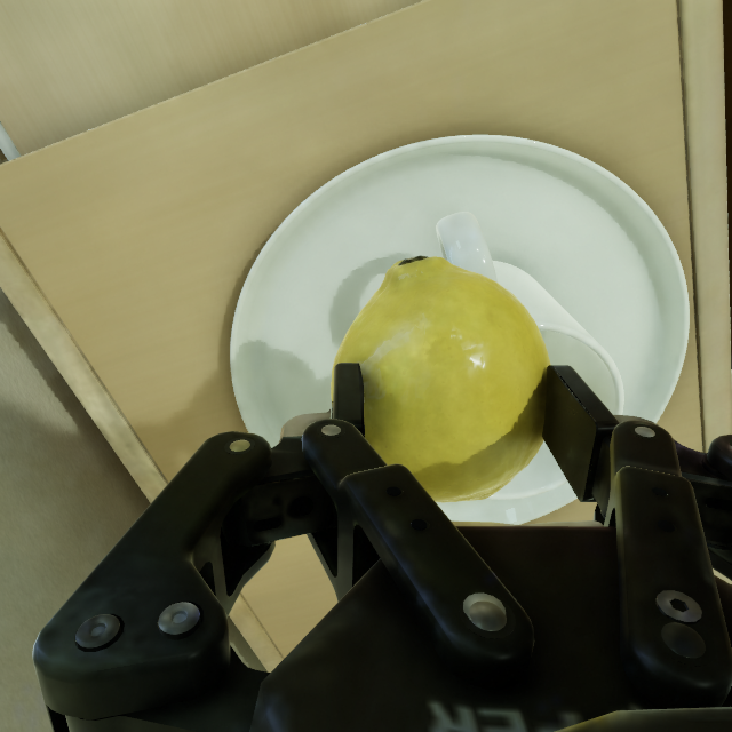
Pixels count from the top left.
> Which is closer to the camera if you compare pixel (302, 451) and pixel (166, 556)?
Looks like pixel (166, 556).
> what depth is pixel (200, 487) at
10.4 centimetres or so.
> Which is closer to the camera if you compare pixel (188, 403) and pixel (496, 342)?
Pixel (496, 342), I think.
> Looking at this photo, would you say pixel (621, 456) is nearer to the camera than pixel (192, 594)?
No
